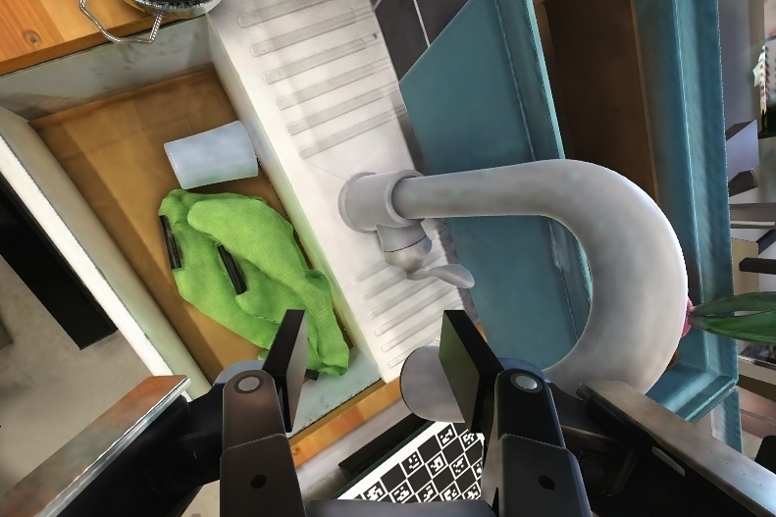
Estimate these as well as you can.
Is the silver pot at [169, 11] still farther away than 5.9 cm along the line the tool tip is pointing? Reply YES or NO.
YES

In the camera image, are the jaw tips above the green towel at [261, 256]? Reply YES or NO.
NO.

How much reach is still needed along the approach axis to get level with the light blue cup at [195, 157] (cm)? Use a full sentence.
Depth-wise, along the approach, the light blue cup at [195, 157] lies in front of the fingers by 18.2 cm.

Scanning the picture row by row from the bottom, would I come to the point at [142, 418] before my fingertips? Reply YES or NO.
YES.

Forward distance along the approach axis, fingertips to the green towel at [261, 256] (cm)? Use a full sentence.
The axial distance from the jaws to the green towel at [261, 256] is 17.0 cm.

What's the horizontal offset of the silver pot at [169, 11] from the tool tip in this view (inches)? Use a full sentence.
Compared with the fingertips, the silver pot at [169, 11] sits off to the side by 4.6 in to the left.

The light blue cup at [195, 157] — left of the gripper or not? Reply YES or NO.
YES

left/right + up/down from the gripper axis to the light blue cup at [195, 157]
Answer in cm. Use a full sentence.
The sideways and vertical offset from the gripper's axis to the light blue cup at [195, 157] is 14.0 cm to the left and 5.8 cm up.

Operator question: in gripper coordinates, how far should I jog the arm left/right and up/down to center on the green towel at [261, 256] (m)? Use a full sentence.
The in-plane displacement from the gripper axis to the green towel at [261, 256] amounts to 0.091 m to the left and 0.024 m down.

